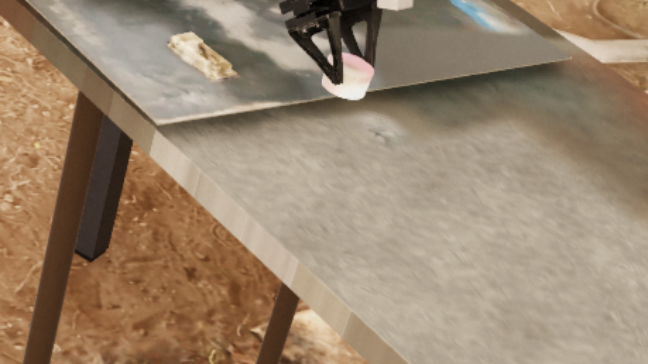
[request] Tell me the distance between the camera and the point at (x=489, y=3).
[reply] The z-distance from the camera to the point at (x=489, y=3) is 1.98 meters.
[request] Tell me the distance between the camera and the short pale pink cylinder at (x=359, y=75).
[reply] The z-distance from the camera to the short pale pink cylinder at (x=359, y=75) is 1.57 meters.
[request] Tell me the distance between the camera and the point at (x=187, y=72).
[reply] The z-distance from the camera to the point at (x=187, y=72) is 1.58 meters.
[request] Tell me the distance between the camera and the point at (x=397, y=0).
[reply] The z-distance from the camera to the point at (x=397, y=0) is 1.51 meters.
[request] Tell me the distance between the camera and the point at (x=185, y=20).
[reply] The z-distance from the camera to the point at (x=185, y=20) is 1.69 meters.
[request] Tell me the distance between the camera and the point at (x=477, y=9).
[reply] The z-distance from the camera to the point at (x=477, y=9) is 1.96 meters.
